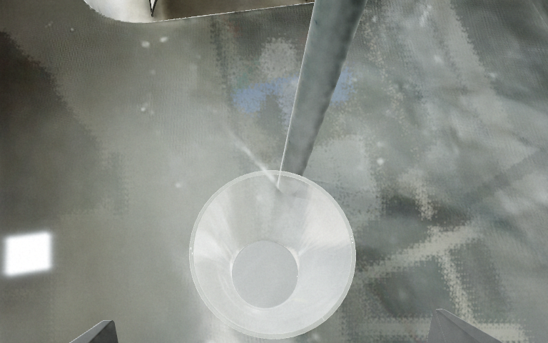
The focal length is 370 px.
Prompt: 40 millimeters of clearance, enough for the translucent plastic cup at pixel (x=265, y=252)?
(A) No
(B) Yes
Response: (A) No

